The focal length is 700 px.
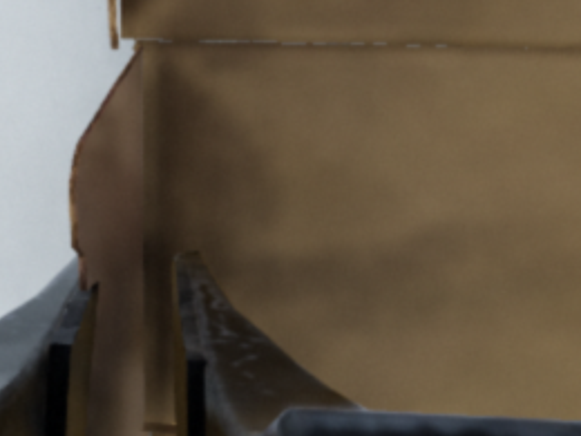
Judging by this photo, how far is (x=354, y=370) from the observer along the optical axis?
0.17 m

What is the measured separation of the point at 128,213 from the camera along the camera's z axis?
0.451 ft

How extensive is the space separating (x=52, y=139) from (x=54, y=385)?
12.3 cm

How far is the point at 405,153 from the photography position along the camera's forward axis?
0.516 ft

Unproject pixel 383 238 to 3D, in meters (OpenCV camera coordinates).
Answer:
(0.019, 0.004, 0.162)

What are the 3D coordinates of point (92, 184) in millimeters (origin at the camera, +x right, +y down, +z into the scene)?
(-33, -6, 112)

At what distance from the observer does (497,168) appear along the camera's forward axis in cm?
16.0

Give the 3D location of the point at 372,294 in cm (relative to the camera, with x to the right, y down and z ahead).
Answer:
(1.7, 1.7, 16.5)

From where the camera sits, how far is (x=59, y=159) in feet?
0.66

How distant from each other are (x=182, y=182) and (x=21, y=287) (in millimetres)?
87

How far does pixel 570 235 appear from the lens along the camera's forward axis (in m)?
0.16

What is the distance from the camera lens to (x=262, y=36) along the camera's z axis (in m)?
0.15

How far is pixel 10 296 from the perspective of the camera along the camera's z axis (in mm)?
212

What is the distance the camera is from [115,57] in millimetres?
194
